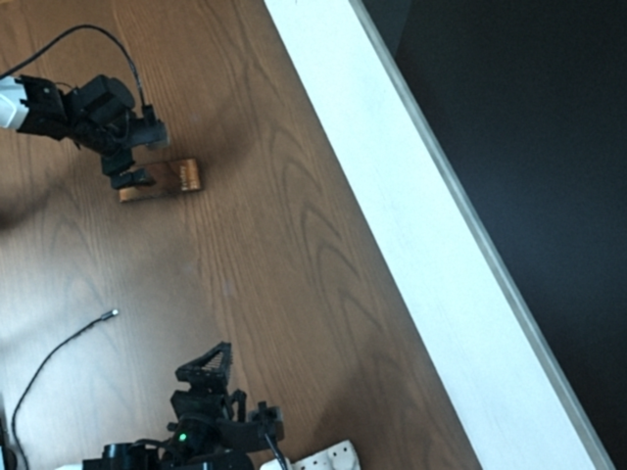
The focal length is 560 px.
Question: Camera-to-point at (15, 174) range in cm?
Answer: around 113.6 centimeters

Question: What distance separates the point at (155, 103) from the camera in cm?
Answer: around 122.9 centimeters

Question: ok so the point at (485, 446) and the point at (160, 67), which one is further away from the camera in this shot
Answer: the point at (160, 67)

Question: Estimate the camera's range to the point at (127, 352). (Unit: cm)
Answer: around 101.5 centimeters

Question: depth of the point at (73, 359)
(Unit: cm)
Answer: around 100.3 centimeters

